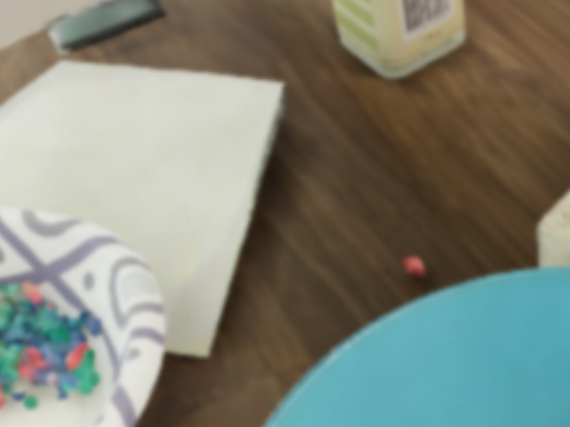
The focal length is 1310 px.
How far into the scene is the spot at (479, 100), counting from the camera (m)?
roughly 0.524 m

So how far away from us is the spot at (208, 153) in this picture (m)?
roughly 0.509 m

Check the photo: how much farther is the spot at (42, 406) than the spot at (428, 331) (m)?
roughly 0.083 m

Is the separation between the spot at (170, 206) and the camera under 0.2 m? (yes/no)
no

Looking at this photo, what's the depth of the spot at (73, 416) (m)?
roughly 0.446 m

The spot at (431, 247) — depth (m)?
roughly 0.473 m

